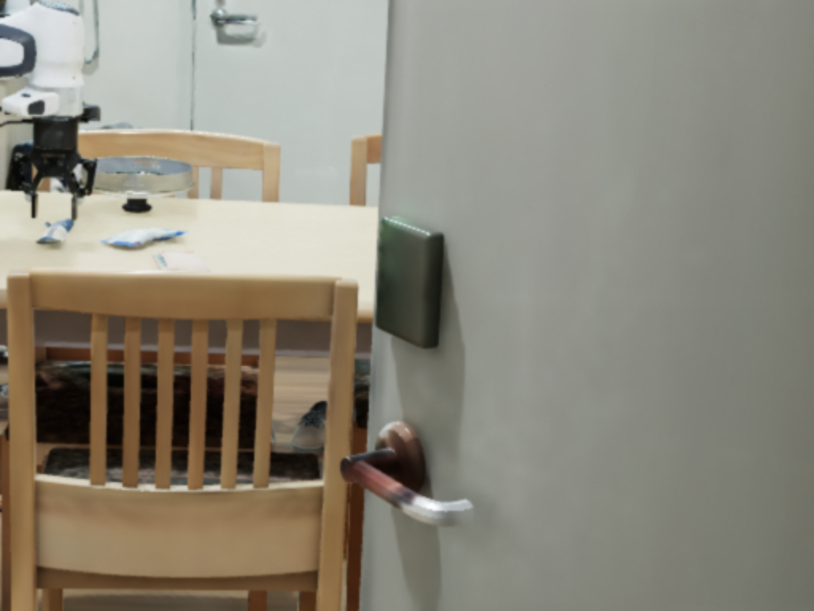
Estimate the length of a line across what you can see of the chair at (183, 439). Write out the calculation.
Physical size ≈ 46.6 cm
Endpoints: (9, 439), (349, 439)
Size in the image = 349 - 9 = 340 px
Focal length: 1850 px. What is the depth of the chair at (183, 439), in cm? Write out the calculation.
Depth = focal length × physical size / size in the image = 1850 × 46.6 / 340 = 253.6 cm
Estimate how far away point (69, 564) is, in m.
2.61
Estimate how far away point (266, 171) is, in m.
3.51
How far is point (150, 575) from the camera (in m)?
2.61
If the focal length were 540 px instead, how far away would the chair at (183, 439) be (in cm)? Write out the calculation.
Depth = focal length × physical size / size in the image = 540 × 46.6 / 340 = 74.0 cm
